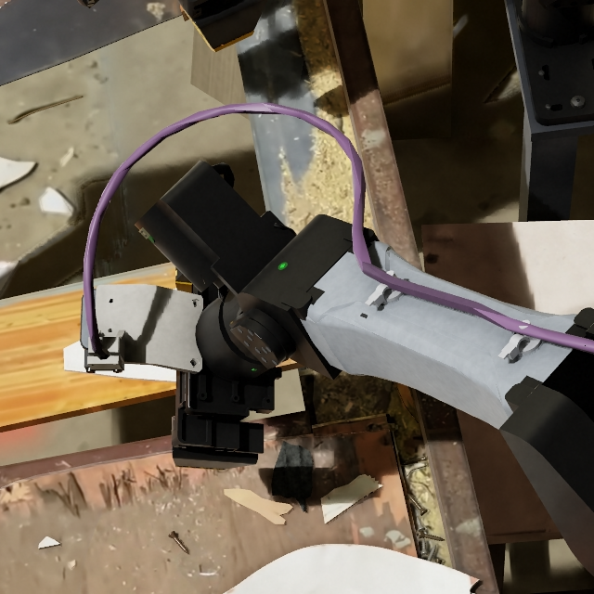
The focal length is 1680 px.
- How far would I have to move to get from pixel (85, 5) to the pale scrap chip near (359, 490) in a straight line?
- I get 0.41 m.
- Is the camera more than 0.62 m away from the wood scrap near (250, 501)?
- Yes
- Which is more close to camera, pixel (85, 5) or pixel (241, 67)?
- Looks like pixel (85, 5).
- Measure the straight-line distance from pixel (27, 477) to the wood scrap near (250, 501).
- Looks like 0.17 m.
